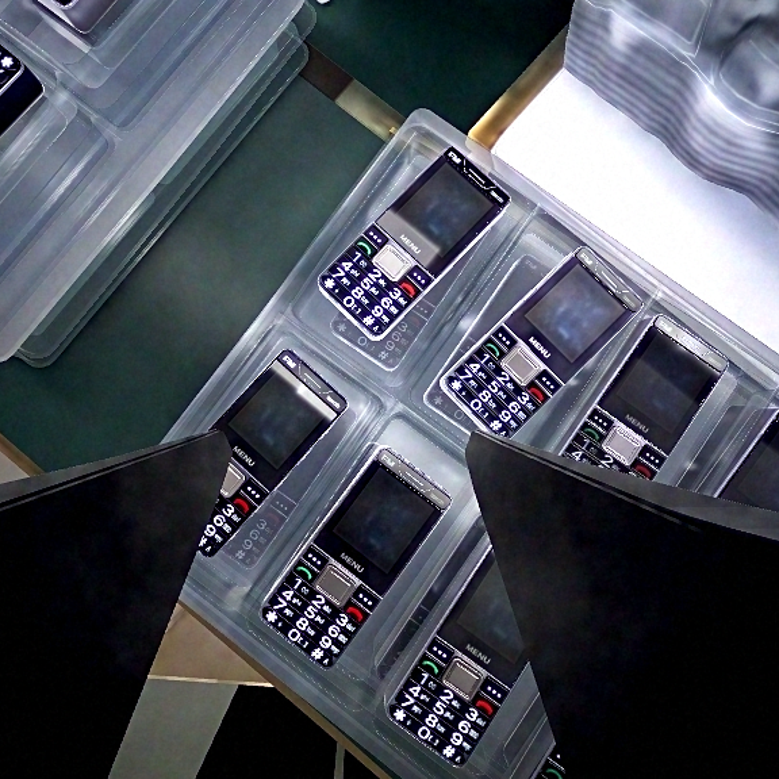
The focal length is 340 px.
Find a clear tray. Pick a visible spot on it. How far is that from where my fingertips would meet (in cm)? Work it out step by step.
Where the fingertips would meet: at (347, 441), depth ≈ 10.4 cm
Clear tray: at (104, 264), depth ≈ 22.8 cm
Ahead = object depth − fingertip depth = 22.8 − 10.4 = 12.4 cm
Right of the fingertips ≈ -16.9 cm
Down from the fingertips ≈ -10.0 cm
Total distance = √(ahead² + right² + down²) = √(12.4² + (-16.9)² + (-10.0)²) = 23.2 cm
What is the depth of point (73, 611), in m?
0.05
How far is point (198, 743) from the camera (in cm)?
94.7
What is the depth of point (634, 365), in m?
0.19
